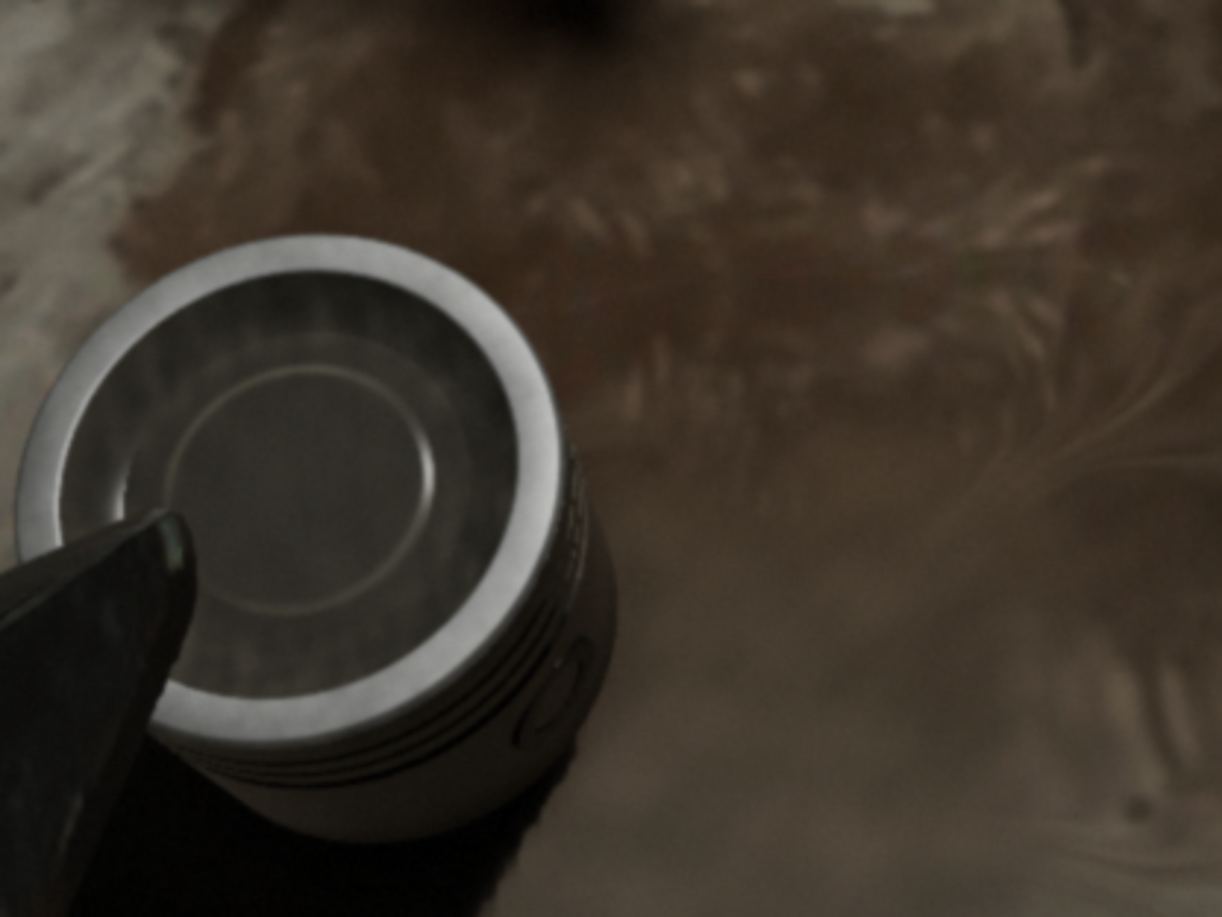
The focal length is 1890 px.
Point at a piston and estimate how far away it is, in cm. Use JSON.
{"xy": [389, 627], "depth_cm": 20.5}
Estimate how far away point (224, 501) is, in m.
0.211
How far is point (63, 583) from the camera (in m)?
0.108
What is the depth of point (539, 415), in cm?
20.9
